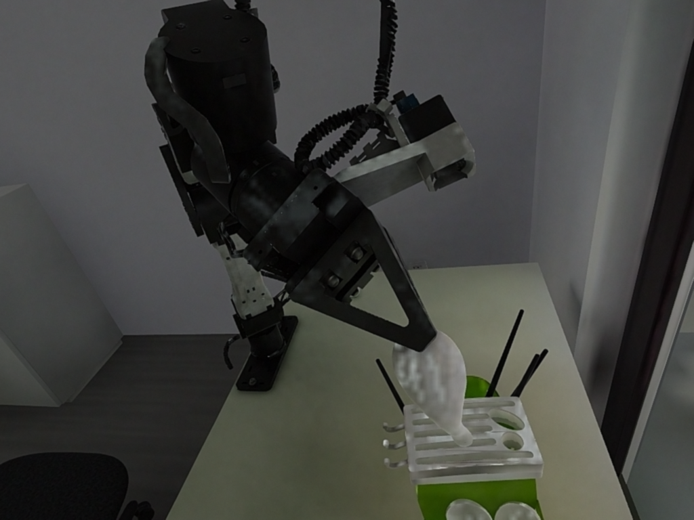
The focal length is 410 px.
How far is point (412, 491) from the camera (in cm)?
56.1
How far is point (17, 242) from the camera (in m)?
1.65
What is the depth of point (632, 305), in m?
0.92
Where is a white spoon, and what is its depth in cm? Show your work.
Position in the image: (434, 378)
Endpoints: (412, 401), (466, 382)
Size in the image = sqrt((466 - 412)**2 + (401 - 382)**2) = 57 px
True size ~ 3.3 cm
Distance from the camera = focal length * true size / size in the image = 410 * 3.3 / 57 = 23.7 cm
